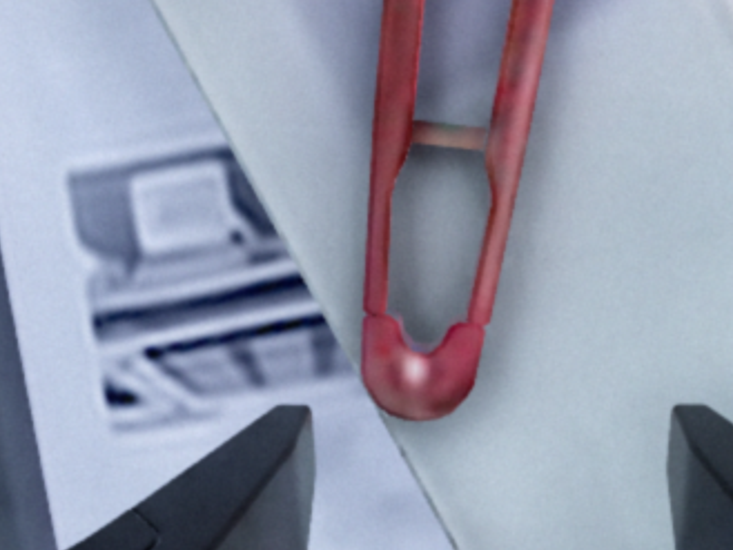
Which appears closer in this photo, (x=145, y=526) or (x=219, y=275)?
(x=145, y=526)

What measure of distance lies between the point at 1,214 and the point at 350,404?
0.095 m

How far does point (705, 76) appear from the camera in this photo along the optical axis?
0.667 feet

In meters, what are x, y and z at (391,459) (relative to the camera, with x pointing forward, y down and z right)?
(0.374, 0.045, 0.006)

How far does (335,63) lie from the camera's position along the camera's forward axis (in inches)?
8.05

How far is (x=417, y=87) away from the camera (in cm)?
20.5

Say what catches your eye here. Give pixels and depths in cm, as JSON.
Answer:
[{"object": "red snips", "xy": [417, 370], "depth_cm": 19.6}]

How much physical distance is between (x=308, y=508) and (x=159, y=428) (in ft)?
0.674

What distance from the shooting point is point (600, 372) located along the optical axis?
0.208 meters

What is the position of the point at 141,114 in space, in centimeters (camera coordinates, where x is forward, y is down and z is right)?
(36.6, -3.8, -5.3)

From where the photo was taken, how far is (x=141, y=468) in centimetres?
37.6

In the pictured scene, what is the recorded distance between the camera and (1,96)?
0.366 meters

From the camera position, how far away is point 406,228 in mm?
207

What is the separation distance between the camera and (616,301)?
0.679ft

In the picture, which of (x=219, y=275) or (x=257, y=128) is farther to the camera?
(x=219, y=275)

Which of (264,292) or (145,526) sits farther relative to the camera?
(264,292)

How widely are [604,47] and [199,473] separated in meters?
0.086

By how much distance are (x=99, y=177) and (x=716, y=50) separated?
19.9cm
